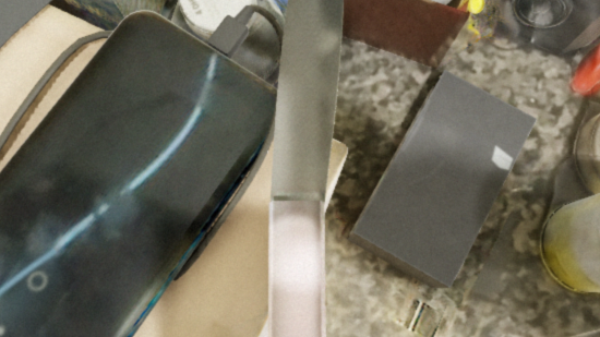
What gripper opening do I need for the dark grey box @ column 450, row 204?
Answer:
104 mm.
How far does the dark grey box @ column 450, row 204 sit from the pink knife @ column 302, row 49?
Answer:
329 mm.
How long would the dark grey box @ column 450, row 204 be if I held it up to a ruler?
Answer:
193 mm.
